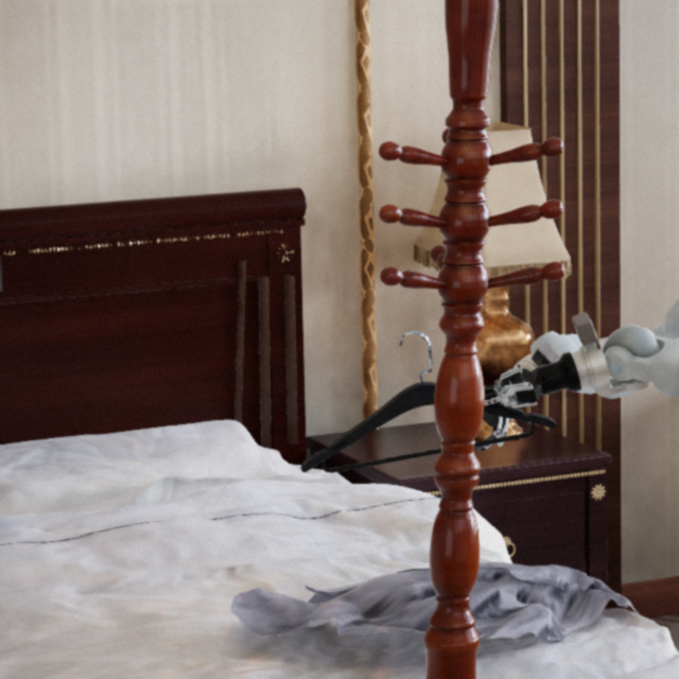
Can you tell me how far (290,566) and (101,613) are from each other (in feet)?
1.476

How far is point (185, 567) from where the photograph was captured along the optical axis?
5.089 metres

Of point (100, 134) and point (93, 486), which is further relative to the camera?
point (100, 134)

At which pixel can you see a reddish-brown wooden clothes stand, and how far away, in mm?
[469, 205], 3822 mm

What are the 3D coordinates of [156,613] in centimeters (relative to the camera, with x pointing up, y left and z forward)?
(-50.1, 33.4, 480.1)

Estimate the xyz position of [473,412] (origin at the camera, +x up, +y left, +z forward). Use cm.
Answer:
(-10.7, -19.7, 387.0)

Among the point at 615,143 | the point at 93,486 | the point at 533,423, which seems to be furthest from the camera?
the point at 615,143

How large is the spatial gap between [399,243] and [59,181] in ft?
2.882

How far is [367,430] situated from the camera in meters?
4.432

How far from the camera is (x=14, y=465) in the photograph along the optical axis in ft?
18.894

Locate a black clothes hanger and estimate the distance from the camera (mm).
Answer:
(425, 395), 4424 mm

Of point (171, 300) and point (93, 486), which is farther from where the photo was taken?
point (171, 300)

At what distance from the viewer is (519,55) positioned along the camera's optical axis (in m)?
6.406

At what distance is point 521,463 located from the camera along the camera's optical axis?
601.4 cm

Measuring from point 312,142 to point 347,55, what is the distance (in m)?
0.223

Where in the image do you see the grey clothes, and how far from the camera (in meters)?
(363,608), 4.589 meters

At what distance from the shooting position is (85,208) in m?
5.975

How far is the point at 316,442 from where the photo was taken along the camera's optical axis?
20.631 feet

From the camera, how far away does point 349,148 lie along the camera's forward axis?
20.665 feet

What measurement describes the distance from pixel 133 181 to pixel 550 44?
1.110m
